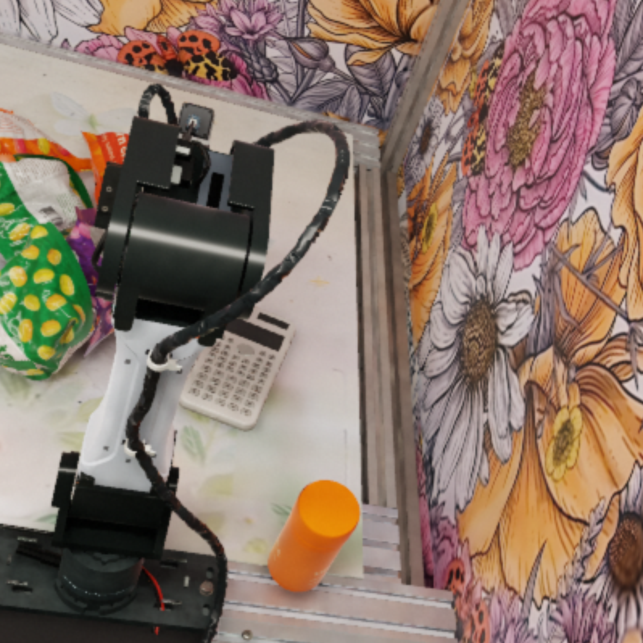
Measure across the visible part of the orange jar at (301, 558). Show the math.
Real size ≈ 5.1 cm
Edges: (274, 543), (325, 572)
Size in the image = √((325 - 274)² + (572 - 543)²) = 59 px
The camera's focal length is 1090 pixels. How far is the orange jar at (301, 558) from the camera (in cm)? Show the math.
Depth = focal length · real size / size in the image = 1090 · 5.1 / 59 = 94.2 cm
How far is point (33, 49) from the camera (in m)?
1.41
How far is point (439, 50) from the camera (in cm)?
145.3
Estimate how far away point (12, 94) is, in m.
1.31
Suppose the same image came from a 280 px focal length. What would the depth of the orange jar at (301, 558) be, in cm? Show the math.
Depth = focal length · real size / size in the image = 280 · 5.1 / 59 = 24.2 cm
